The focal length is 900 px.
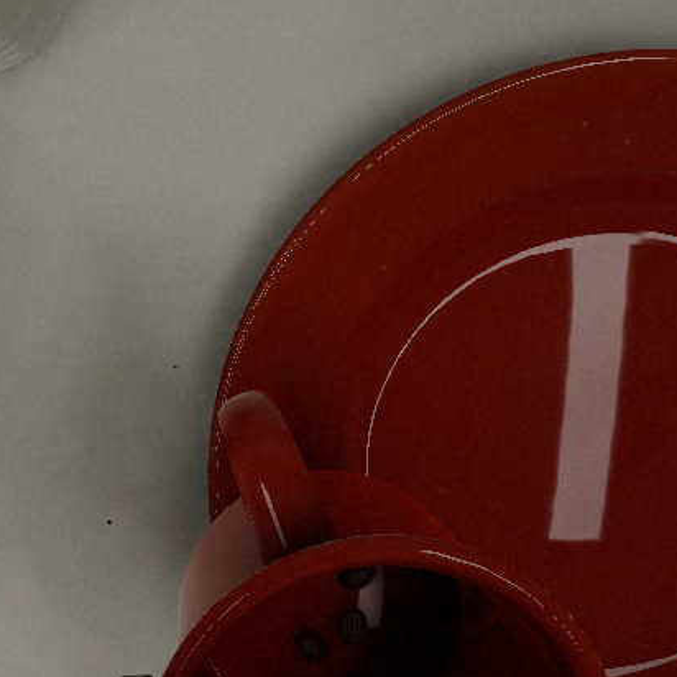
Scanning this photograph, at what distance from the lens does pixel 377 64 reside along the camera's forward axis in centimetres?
28.8

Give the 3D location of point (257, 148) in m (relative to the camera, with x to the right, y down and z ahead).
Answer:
(-0.027, -0.060, 0.289)

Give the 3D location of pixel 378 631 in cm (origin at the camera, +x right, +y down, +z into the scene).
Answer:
(1.0, 8.1, 24.9)

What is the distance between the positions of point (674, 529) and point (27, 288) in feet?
0.76

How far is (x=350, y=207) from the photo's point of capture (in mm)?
272

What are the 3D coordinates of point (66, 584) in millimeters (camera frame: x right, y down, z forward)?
(-97, 87, 306)

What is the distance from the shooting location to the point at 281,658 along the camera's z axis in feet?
0.80

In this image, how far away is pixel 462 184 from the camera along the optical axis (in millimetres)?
278

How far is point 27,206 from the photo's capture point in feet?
0.93

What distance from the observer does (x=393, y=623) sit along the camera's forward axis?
245mm

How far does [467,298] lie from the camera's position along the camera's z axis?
11.85 inches

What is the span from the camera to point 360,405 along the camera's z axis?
30.2 centimetres

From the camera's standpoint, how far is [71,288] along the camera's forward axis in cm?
29.0
